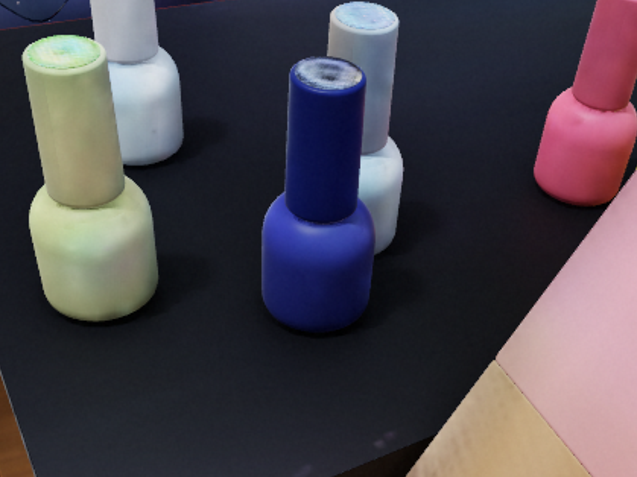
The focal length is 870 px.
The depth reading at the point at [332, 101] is 0.207 m.
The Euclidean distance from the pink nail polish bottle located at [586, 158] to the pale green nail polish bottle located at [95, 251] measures 0.162 m.
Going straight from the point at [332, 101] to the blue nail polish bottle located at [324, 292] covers 0.056 m.
